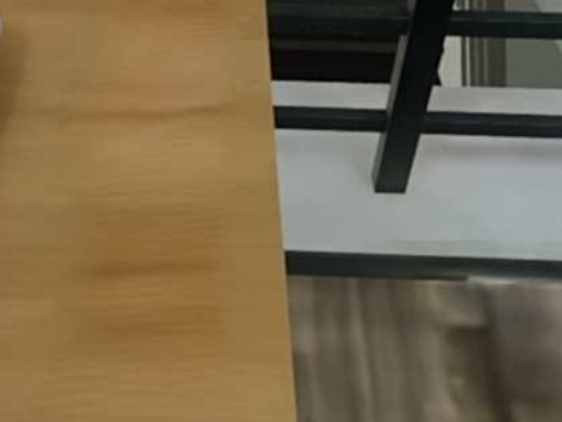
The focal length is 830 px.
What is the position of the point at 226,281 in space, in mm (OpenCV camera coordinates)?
(-25, 32, 375)

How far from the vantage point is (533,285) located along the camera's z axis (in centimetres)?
145.6

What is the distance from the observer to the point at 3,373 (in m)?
0.327

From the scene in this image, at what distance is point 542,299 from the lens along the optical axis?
4.705 feet

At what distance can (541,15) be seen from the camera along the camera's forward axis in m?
1.254

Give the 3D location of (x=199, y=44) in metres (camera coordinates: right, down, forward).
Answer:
(-0.051, -0.102, 0.512)

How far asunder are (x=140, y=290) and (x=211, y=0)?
0.835ft

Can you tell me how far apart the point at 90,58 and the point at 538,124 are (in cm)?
101.8

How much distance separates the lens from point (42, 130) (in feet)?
1.444

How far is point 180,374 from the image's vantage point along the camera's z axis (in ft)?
1.102

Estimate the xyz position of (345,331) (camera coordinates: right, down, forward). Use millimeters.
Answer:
(99, 193, 1342)

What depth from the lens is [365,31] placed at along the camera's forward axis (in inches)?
48.63

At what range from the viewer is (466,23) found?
123.6 cm

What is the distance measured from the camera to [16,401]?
318mm
